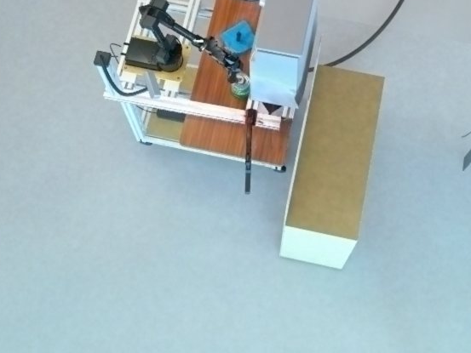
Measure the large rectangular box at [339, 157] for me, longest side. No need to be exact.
About 0.8 m
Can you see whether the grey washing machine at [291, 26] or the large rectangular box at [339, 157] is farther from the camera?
The large rectangular box
